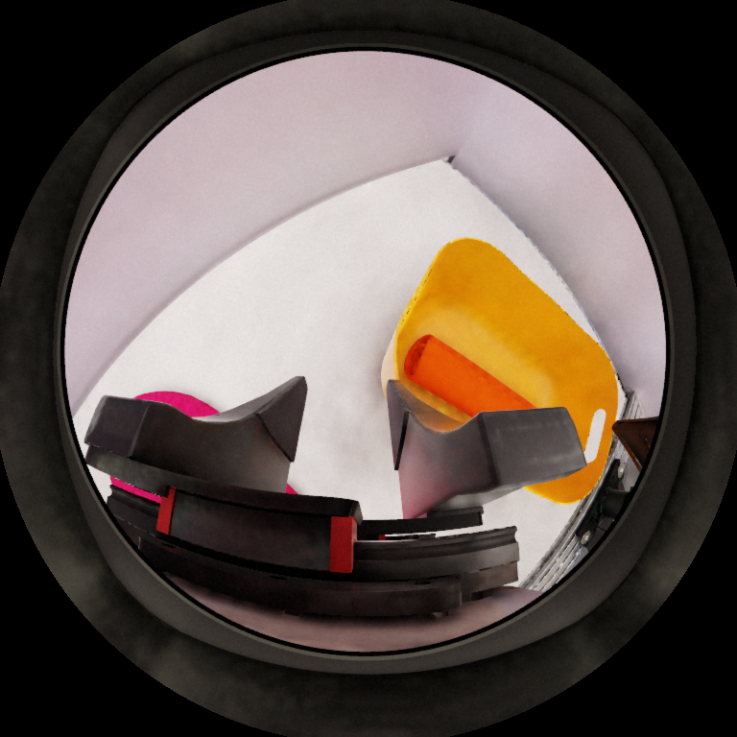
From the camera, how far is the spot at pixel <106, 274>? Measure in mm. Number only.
160
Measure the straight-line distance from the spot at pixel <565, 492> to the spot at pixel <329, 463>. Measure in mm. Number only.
289
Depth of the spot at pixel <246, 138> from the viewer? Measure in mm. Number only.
166
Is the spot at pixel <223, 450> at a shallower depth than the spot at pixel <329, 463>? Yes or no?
Yes.
